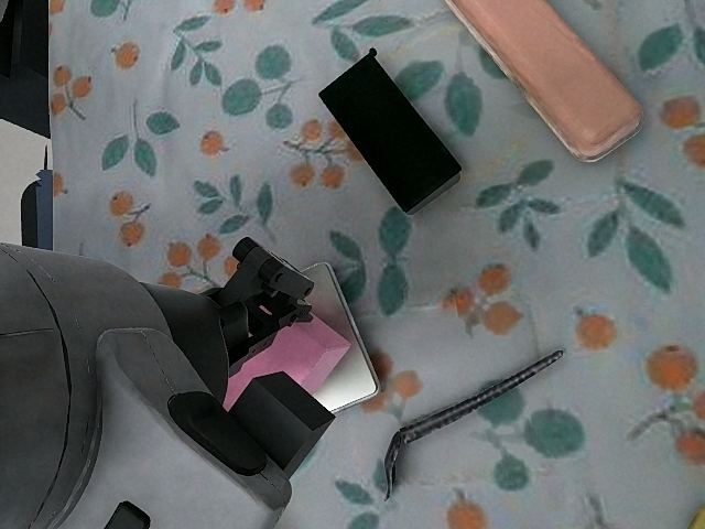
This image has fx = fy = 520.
Q: Can you tell if the black eraser block at [360, 104] is more than 30 centimetres away from the camera? Yes or no?
A: yes
Q: How far into the scene is the long pink orange case at [562, 75], counting from the camera?
A: around 34.2 centimetres
Q: From the camera's point of view, which is nearer: the spot at pixel [566, 315] or the spot at pixel [272, 527]?
A: the spot at pixel [272, 527]
Q: Estimate how far from the lens the spot at pixel [477, 524] is.
A: around 34.5 centimetres
Q: How far is the spot at pixel [472, 7] from me, looking through this camera?
A: around 36.5 centimetres
Q: What's the distance to the spot at pixel [392, 107] from the camera position?
A: around 36.5 centimetres
